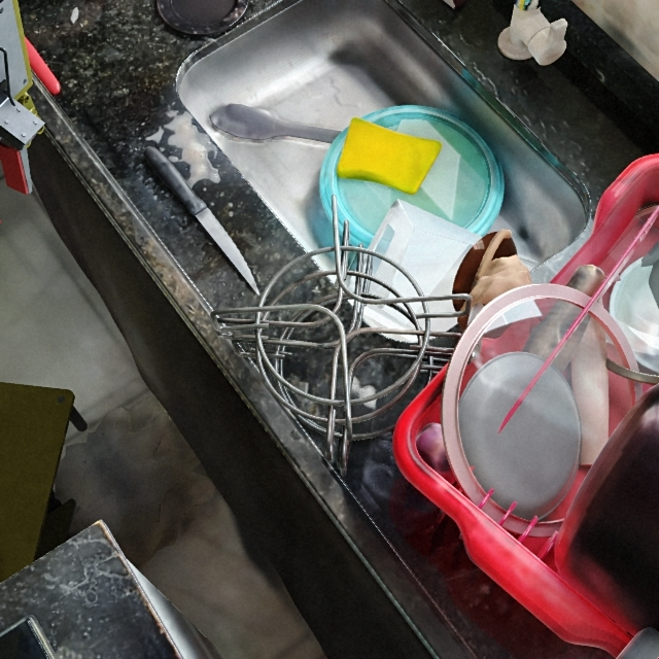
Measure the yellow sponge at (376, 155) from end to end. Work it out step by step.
True span ≈ 10.5 cm
Edge pixels: (343, 146), (429, 170)
Span in pixels = √((429 - 343)² + (170 - 146)²) = 89 px
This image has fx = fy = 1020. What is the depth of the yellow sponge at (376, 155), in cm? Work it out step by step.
Distance from the camera = focal length · true span / span in pixels = 1020 · 10.5 / 89 = 120.3 cm
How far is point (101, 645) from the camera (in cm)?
95.2
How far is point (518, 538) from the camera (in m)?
0.926
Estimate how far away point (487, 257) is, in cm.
101.5
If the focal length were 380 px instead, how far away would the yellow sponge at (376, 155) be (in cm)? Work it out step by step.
Distance from the camera = focal length · true span / span in pixels = 380 · 10.5 / 89 = 44.8 cm
